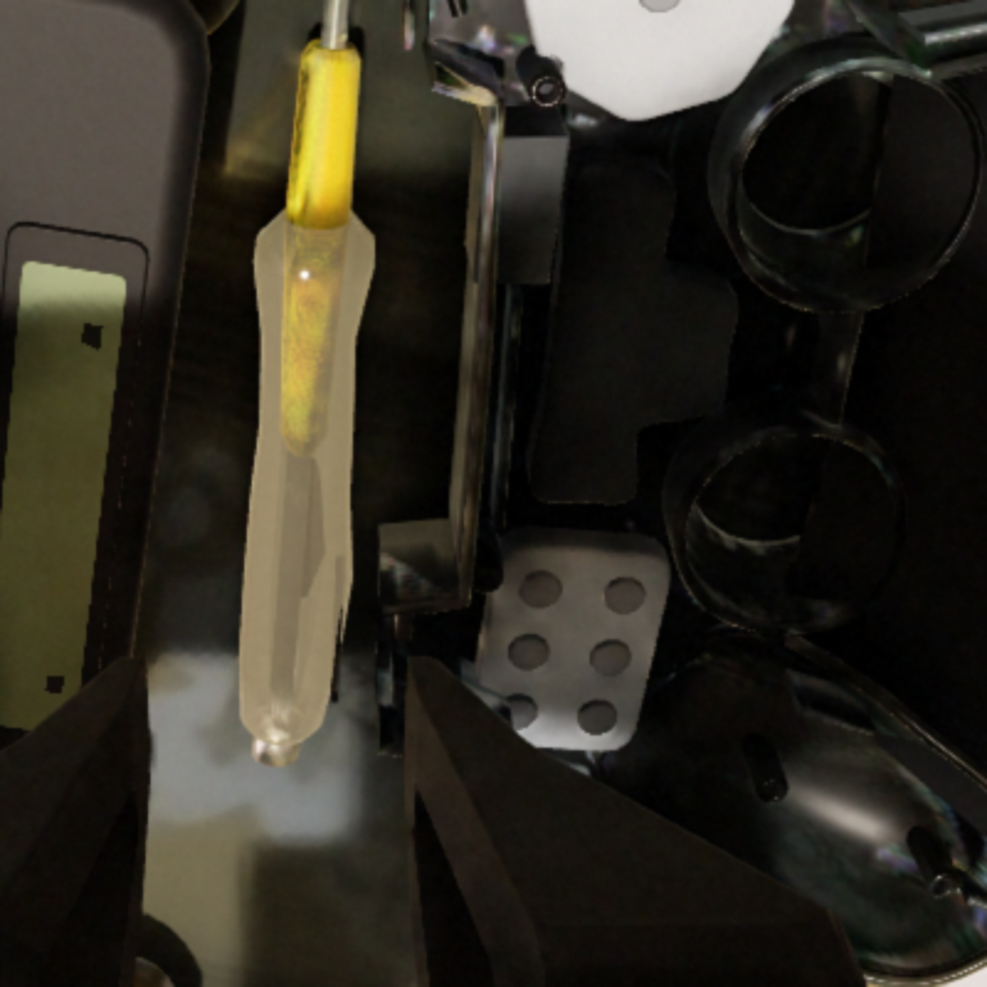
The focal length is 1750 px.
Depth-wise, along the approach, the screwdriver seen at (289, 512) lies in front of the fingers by 1.9 inches.
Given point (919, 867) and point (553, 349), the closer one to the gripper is point (553, 349).
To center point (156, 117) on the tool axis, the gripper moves 0.5 inches left and 2.2 inches up.
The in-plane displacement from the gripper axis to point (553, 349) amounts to 1.3 inches right and 0.7 inches up.
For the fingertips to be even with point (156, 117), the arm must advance 0.9 inches.
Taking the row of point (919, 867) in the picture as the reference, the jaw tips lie above it.
